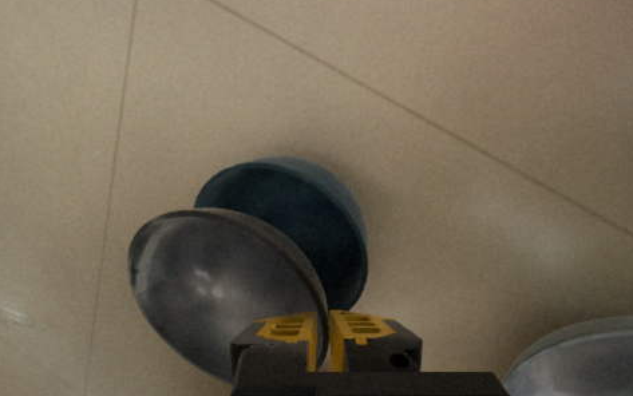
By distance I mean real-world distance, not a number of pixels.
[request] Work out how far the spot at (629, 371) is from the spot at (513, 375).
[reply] approximately 8.6 cm
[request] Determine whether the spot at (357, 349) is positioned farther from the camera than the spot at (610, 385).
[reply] no
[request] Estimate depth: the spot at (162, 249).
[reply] approximately 20.9 cm
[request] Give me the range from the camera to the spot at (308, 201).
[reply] approximately 26.1 cm
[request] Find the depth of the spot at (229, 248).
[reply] approximately 21.7 cm
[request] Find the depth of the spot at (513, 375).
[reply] approximately 22.3 cm
